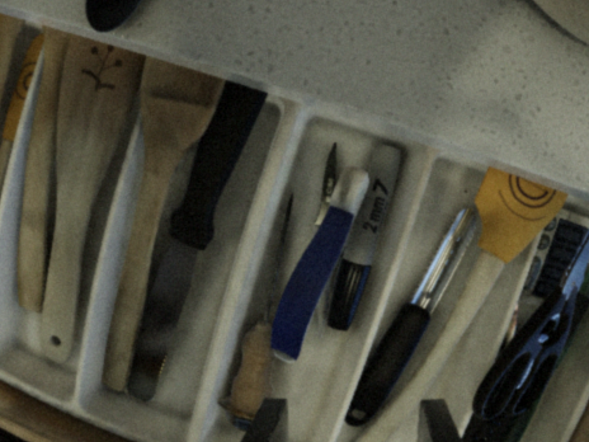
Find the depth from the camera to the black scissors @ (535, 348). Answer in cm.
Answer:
31.7
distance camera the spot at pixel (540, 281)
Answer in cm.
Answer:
34.5
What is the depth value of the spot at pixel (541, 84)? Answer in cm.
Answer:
19.3
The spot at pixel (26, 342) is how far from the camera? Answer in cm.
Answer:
38.5
